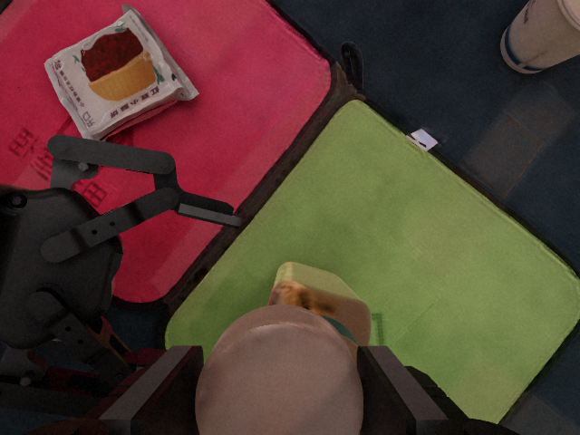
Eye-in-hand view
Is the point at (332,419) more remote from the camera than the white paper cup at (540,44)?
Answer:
No
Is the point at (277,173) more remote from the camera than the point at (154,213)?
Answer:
Yes
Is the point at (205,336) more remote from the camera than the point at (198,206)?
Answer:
Yes
